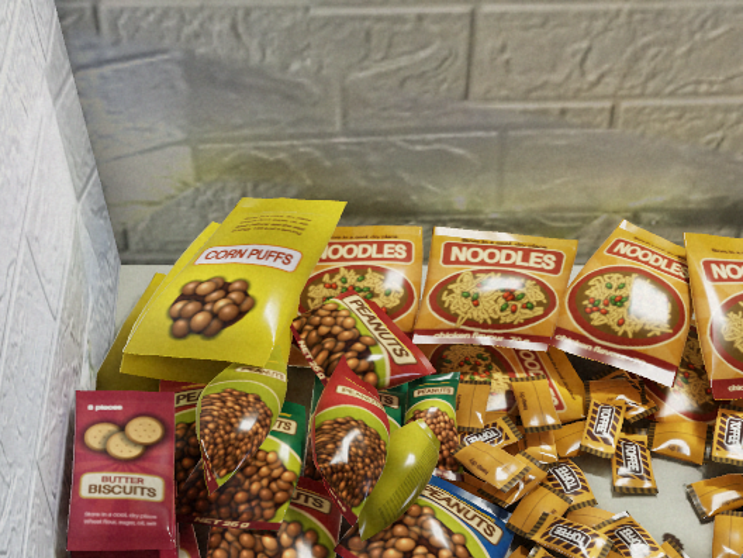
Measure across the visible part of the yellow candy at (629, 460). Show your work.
Actual span ≈ 2.8 cm
Endpoints: (612, 461), (650, 459)
Span in pixels = sqrt((650 - 612)^2 + (461 - 459)^2) = 38 px
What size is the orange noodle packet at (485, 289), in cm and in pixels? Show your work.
Actual span ≈ 9.8 cm
Endpoints: (425, 284), (562, 297)
Span in pixels = sqrt((562 - 425)^2 + (297 - 284)^2) = 138 px
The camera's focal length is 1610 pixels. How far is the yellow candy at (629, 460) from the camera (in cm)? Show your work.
Depth = focal length * actual span / span in pixels = 1610 * 2.8 / 38 = 118.6 cm
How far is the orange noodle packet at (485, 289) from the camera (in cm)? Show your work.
Depth = focal length * actual span / span in pixels = 1610 * 9.8 / 138 = 114.3 cm
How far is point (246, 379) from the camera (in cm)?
103.4
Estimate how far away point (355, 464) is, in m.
1.023
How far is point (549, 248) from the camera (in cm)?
115.1
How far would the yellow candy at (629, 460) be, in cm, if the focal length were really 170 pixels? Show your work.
Depth = focal length * actual span / span in pixels = 170 * 2.8 / 38 = 12.5 cm
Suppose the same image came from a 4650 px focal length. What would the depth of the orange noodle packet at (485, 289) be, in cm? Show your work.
Depth = focal length * actual span / span in pixels = 4650 * 9.8 / 138 = 330.2 cm
